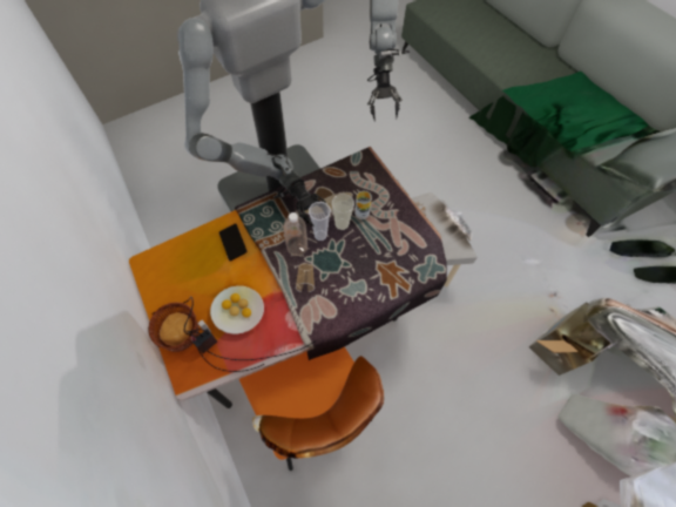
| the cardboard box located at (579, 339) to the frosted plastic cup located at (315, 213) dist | 4.3 ft |
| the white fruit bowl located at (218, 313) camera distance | 5.2 ft |
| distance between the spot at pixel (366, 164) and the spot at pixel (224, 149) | 2.2 ft |
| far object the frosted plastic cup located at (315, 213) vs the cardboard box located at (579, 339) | the cardboard box |
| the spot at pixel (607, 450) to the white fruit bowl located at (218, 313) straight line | 5.5 ft |
